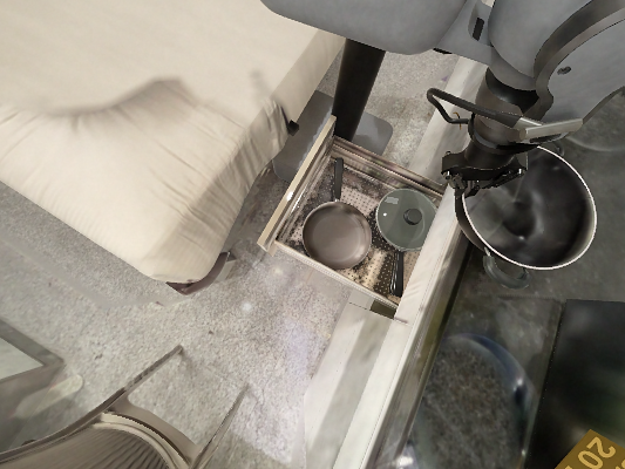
depth reading for the black frying pan at (399, 284): 69.0 cm.
camera depth of the point at (524, 1): 13.3 cm.
the point at (231, 222) distance from viewpoint: 77.4 cm.
camera-nearest of the point at (88, 188) and the point at (498, 149): The point at (498, 149).
which farther the point at (366, 170) or the point at (134, 178): The point at (366, 170).
the point at (66, 54) range from camera: 70.1 cm.
est. distance the point at (88, 188) to the black frying pan at (399, 284): 97.1 cm.
